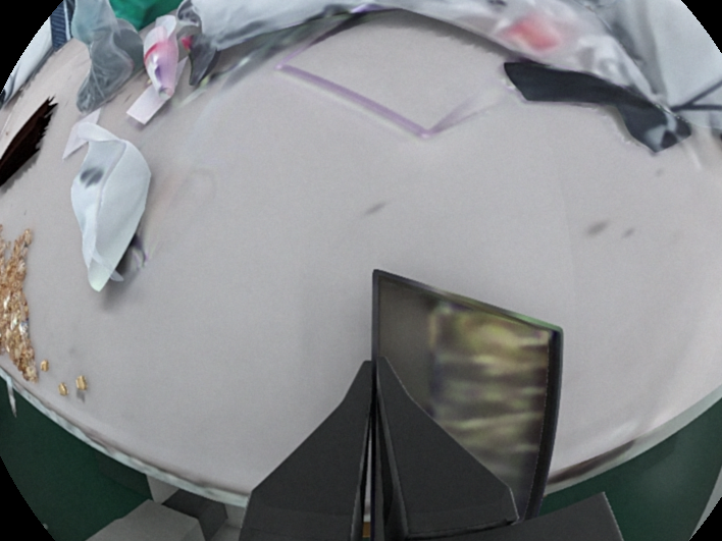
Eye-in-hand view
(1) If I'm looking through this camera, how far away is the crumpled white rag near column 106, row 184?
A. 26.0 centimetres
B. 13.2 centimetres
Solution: B
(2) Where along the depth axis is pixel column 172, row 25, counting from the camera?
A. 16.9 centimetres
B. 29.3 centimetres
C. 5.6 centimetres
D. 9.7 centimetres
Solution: A
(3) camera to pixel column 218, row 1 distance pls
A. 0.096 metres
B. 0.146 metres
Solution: B
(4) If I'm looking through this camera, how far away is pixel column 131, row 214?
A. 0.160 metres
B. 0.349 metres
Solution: A
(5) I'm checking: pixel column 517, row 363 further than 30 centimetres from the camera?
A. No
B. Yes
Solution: A
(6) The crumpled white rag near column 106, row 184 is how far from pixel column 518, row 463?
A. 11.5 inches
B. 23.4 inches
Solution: A
